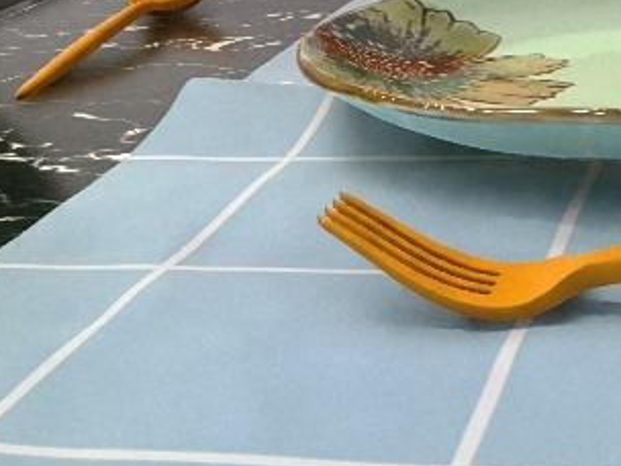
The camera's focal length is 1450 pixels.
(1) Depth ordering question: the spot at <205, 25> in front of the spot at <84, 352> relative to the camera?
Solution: no
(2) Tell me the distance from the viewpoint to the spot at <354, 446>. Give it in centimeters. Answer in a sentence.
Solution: Looking through the camera, the spot at <354, 446> is about 22.2 cm away.
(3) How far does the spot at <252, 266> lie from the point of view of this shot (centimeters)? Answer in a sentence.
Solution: In this image, the depth of the spot at <252, 266> is roughly 30.7 cm.
